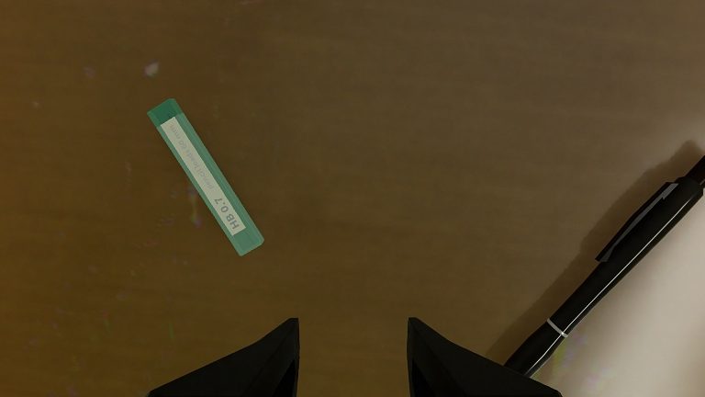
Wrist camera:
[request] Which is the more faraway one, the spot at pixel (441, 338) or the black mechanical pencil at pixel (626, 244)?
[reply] The black mechanical pencil at pixel (626, 244)
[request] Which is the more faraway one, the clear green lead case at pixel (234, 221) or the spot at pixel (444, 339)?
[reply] The clear green lead case at pixel (234, 221)
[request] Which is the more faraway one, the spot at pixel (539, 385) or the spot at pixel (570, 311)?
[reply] The spot at pixel (570, 311)
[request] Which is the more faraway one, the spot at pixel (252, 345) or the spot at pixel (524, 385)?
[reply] The spot at pixel (252, 345)
